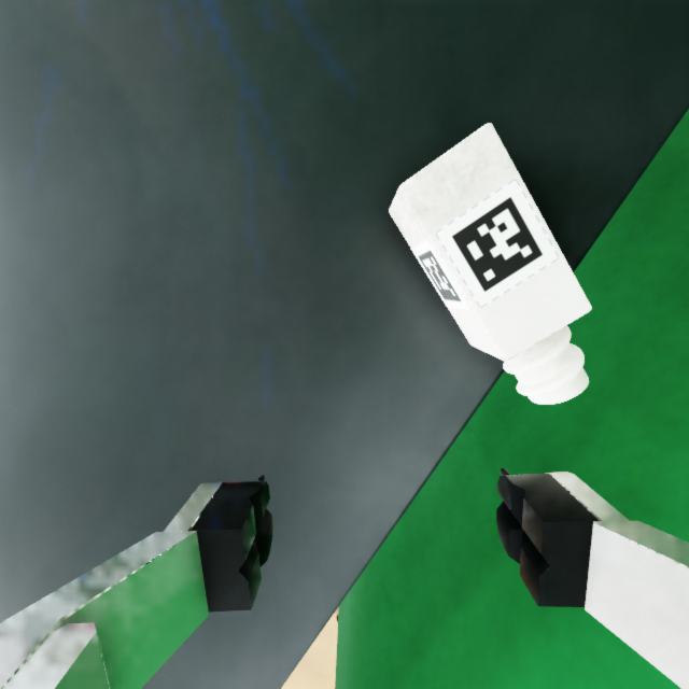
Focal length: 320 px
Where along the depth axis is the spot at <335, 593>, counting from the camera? 15.1cm
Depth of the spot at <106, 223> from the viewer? 12.4cm
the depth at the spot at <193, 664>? 16.1cm
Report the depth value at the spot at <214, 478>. 14.2cm
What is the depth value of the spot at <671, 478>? 29.5cm
